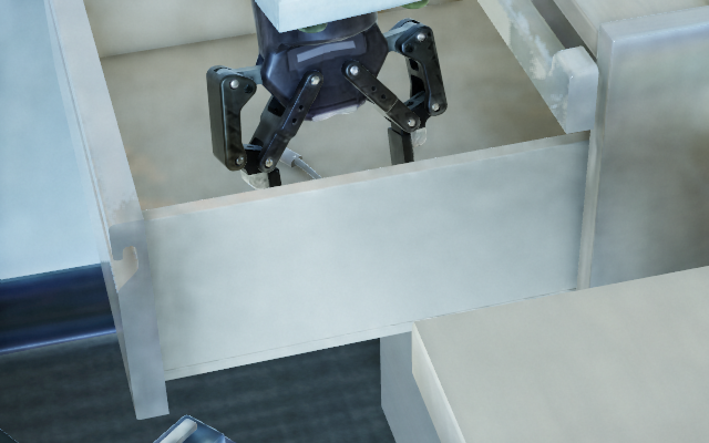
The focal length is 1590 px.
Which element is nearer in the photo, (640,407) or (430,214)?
(640,407)

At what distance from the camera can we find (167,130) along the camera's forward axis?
1105 millimetres

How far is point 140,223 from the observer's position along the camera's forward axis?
825 millimetres

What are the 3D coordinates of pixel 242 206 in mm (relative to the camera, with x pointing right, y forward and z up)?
(-61, 858, 8)

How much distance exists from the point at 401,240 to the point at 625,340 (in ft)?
1.07

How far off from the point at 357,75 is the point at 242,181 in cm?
13.4

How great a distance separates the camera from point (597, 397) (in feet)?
1.85

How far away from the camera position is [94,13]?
115.7 cm

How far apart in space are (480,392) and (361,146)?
0.53m

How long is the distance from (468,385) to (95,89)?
1.386 ft

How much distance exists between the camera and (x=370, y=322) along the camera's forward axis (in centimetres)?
93.5

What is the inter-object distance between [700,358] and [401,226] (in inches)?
13.26

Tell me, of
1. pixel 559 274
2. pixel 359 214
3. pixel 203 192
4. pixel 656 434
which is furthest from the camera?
pixel 203 192

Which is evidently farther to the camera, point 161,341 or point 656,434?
point 161,341

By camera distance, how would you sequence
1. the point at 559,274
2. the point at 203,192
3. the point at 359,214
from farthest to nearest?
the point at 203,192 → the point at 559,274 → the point at 359,214

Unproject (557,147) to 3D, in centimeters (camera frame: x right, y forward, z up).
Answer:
(11.4, 89.2, 4.1)

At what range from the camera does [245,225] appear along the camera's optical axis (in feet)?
2.84

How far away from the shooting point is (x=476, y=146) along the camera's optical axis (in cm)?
108.2

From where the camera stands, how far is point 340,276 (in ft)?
2.98

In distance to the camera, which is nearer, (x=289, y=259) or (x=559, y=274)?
(x=289, y=259)

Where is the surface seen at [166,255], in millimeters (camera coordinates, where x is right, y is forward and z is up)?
(-102, 864, -18)

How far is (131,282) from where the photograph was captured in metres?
0.85

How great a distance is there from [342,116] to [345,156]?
4.8 centimetres
